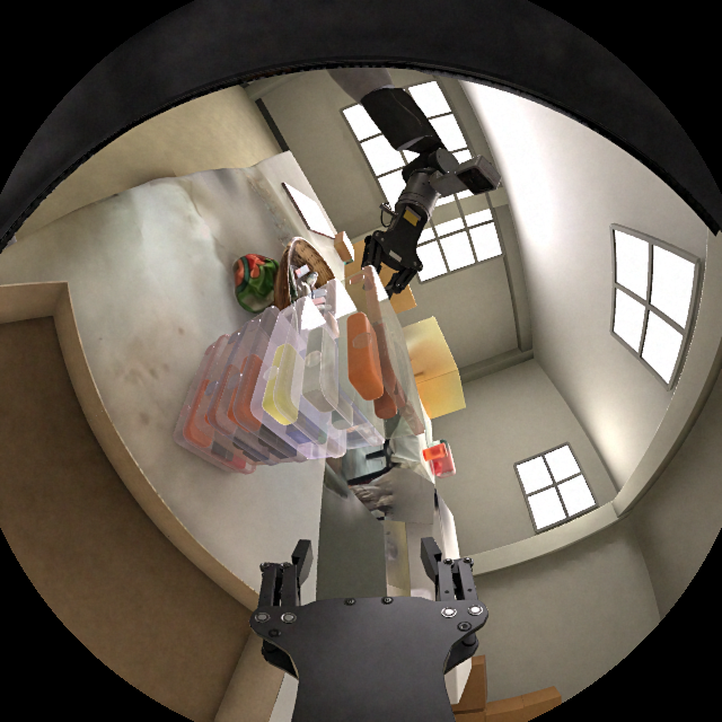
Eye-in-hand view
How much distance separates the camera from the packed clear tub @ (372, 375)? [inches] 7.3 in
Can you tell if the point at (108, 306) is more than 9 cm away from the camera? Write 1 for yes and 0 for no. 1
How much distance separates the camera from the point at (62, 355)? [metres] 0.138 m
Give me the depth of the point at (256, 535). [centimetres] 29.4 cm
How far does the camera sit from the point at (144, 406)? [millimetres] 220 mm
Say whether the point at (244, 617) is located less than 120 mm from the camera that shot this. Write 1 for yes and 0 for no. 0
